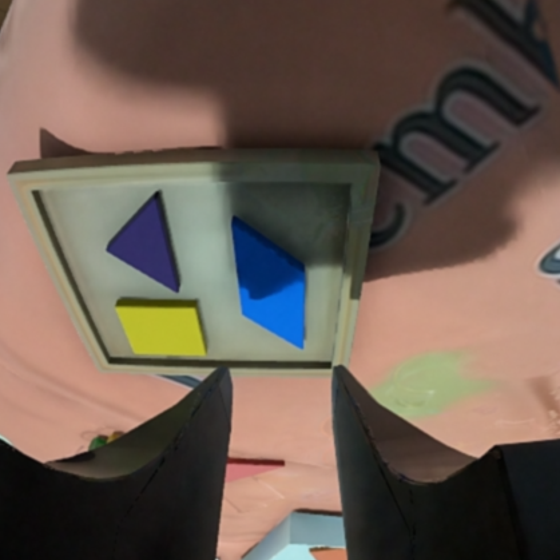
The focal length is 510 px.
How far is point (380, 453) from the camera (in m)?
0.079
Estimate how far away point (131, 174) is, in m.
0.132
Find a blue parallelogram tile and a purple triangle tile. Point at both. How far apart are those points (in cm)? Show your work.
Blue parallelogram tile: at (282, 297), depth ≈ 17.1 cm
Purple triangle tile: at (150, 243), depth ≈ 15.2 cm
Offset across the image ≈ 4.3 cm
Depth offset = 17.1 − 15.2 = 1.9 cm
Distance = √(offset across the image² + depth offset²) = √(4.3² + 1.9²) = 4.7 cm
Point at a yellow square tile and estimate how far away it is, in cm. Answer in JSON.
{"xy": [179, 328], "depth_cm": 18.4}
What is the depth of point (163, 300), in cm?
17.7
